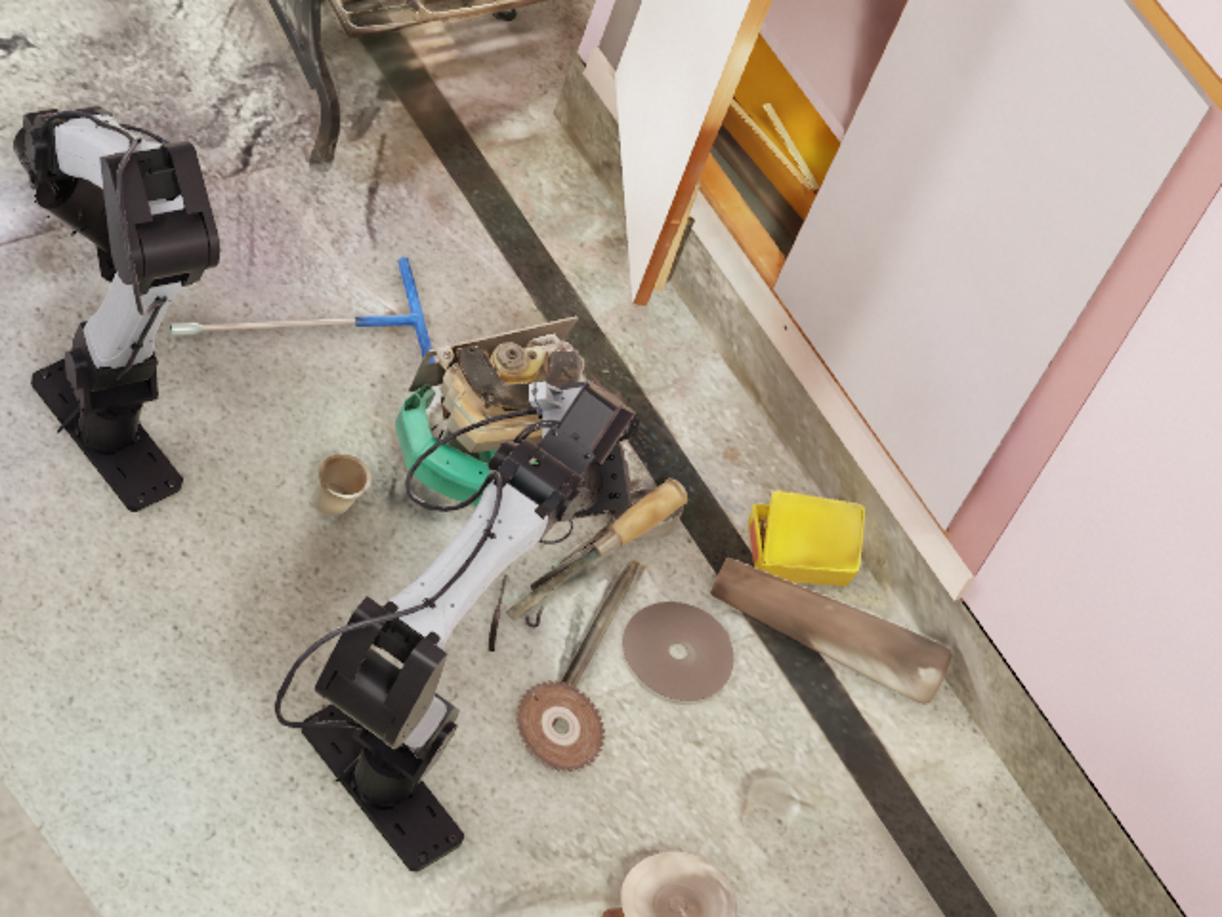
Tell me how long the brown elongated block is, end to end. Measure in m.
0.3 m
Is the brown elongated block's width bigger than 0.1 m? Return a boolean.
False
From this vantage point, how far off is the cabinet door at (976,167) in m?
3.1 m
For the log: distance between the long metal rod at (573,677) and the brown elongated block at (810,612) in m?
0.3 m
